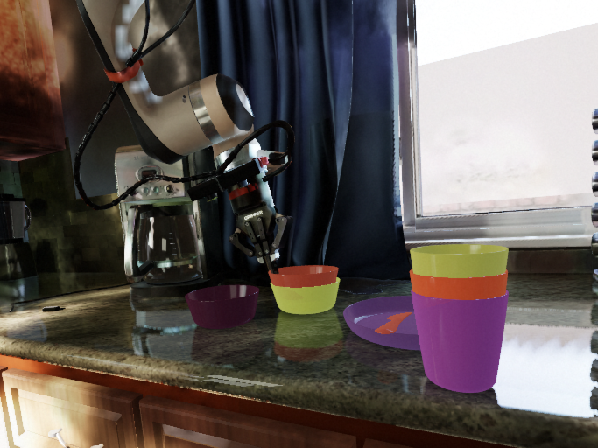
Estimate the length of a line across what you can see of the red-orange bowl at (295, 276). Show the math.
True size ~ 10.9 cm
Edges: (270, 278), (336, 274)
Size in pixels = sqrt((336 - 270)**2 + (278 - 274)**2) = 66 px
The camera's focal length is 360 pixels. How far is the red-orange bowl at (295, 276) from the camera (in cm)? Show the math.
Depth = focal length * true size / size in pixels = 360 * 10.9 / 66 = 59.5 cm
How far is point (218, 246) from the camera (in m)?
0.949
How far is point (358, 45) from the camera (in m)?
0.793
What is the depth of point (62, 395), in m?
0.552
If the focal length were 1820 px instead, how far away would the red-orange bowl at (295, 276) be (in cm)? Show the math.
Depth = focal length * true size / size in pixels = 1820 * 10.9 / 66 = 300.6 cm
